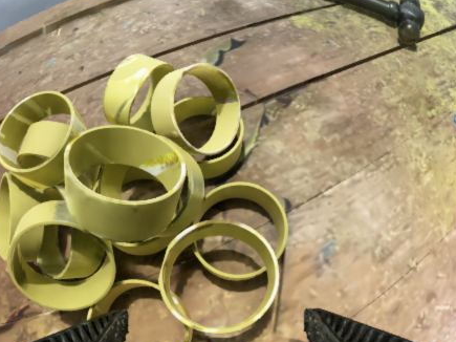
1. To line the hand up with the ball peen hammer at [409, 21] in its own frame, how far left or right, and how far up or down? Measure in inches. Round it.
8 in to the right, then 6 in up
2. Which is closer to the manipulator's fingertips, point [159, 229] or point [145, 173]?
Point [159, 229]
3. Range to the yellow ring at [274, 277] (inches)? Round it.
5 in
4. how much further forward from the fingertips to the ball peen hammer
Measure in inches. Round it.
6 in
